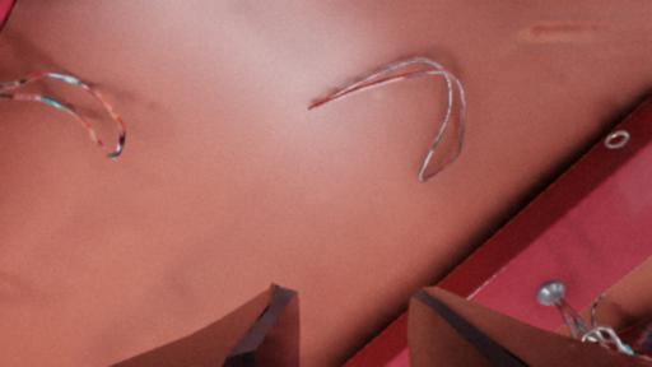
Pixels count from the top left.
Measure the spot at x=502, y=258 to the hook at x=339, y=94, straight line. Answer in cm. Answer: 7.7
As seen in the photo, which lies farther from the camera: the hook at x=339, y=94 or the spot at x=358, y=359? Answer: spot at x=358, y=359
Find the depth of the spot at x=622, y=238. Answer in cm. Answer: 18.4
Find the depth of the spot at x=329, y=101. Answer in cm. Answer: 16.4
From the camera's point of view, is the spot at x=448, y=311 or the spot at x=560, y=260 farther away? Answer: spot at x=560, y=260
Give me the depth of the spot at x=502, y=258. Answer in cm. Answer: 18.5
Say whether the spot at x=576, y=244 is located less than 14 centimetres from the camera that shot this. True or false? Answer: False.
